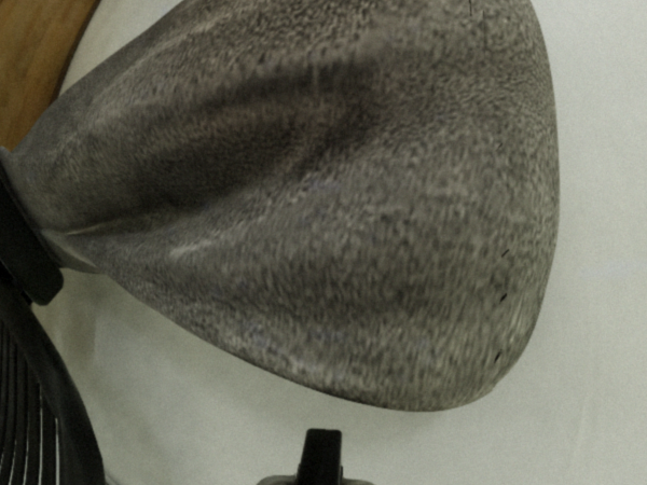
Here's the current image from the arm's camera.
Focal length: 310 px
1. Which is further off, the black chair @ (x=24, y=279) or the point at (x=245, y=194)? Return JSON.
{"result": "black chair @ (x=24, y=279)"}
2. Which is further off, the point at (x=278, y=206) or the point at (x=567, y=198)? Return JSON.
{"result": "point at (x=567, y=198)"}
3. What's the camera depth reading for the point at (x=434, y=107) in centimetres? Return JSON.
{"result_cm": 7.8}
4. Range to the point at (x=407, y=2) in centimetres? Return JSON.
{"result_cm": 6.9}
5. Give the depth of the point at (x=326, y=209) relative to the camera. I need it in centimetres. Return JSON.
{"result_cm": 9.0}
6. Give me the depth of the point at (x=273, y=229). I need it in centimetres. Return JSON.
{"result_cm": 9.8}
7. need distance the point at (x=407, y=2) to the black chair @ (x=24, y=279)
I need it in centimetres. Return JSON.
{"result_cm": 39.9}
